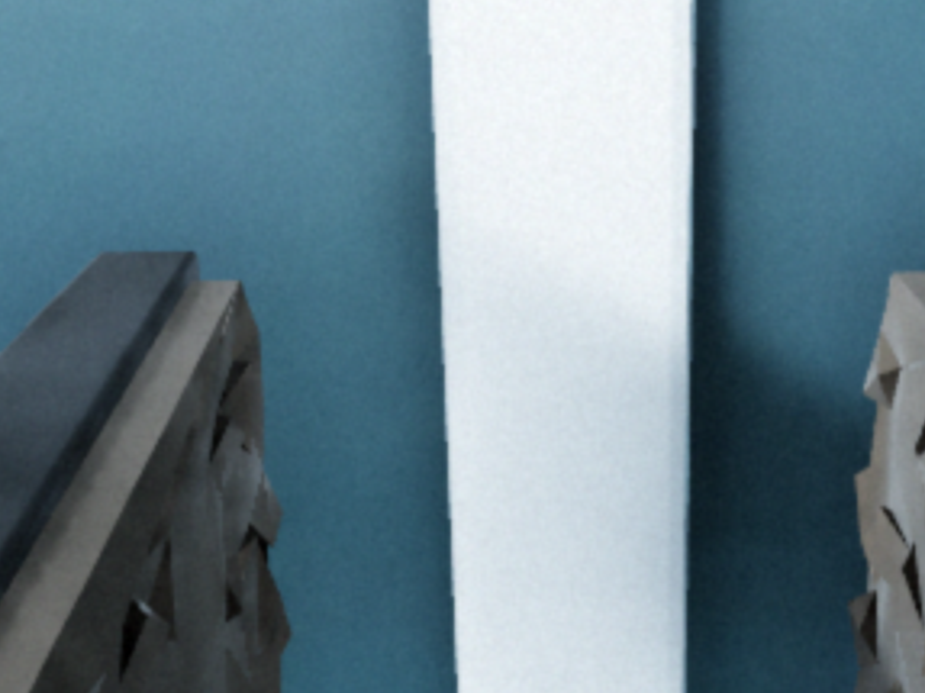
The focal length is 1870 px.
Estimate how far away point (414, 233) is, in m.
0.104
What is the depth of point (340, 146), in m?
0.102
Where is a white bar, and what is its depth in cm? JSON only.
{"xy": [604, 62], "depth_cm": 9.5}
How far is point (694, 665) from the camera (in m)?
0.115
